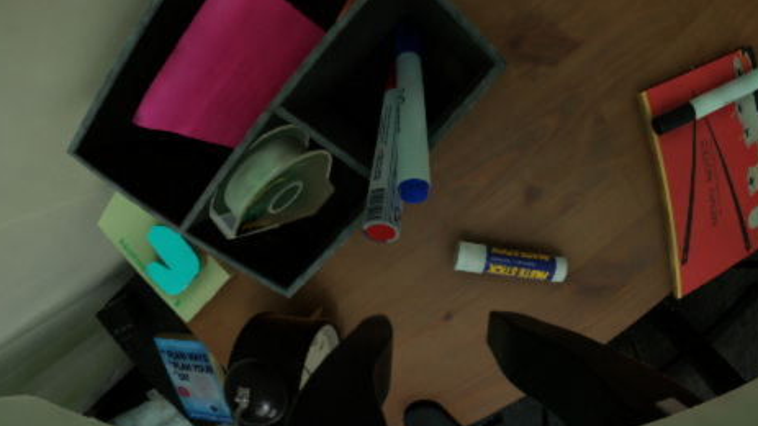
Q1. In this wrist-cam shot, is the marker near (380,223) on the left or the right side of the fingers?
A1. I'm going with left.

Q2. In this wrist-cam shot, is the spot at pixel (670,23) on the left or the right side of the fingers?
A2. I'm going with right.

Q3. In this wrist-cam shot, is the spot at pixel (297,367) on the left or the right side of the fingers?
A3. I'm going with left.

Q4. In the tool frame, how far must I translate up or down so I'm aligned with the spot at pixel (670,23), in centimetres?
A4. The gripper's vertical error to the spot at pixel (670,23), expressed in its own frame, is 17.4 cm up.

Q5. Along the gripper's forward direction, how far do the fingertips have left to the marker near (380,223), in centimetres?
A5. Estimated 2.4 cm.

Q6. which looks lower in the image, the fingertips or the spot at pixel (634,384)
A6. The spot at pixel (634,384) is lower in the image.

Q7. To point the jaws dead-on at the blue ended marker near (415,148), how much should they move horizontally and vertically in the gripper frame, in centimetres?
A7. The in-plane displacement from the gripper axis to the blue ended marker near (415,148) amounts to 0.6 cm left and 7.2 cm up.

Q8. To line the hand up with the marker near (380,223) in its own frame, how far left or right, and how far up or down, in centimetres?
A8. Move the gripper 2.3 cm left and 3.9 cm up.

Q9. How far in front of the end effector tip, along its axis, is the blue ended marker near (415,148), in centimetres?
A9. It's 3.9 cm.

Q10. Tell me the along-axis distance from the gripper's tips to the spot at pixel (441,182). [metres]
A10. The spot at pixel (441,182): 0.132 m.

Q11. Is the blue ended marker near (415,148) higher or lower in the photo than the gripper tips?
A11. In the photo, the blue ended marker near (415,148) appears higher than the gripper tips.

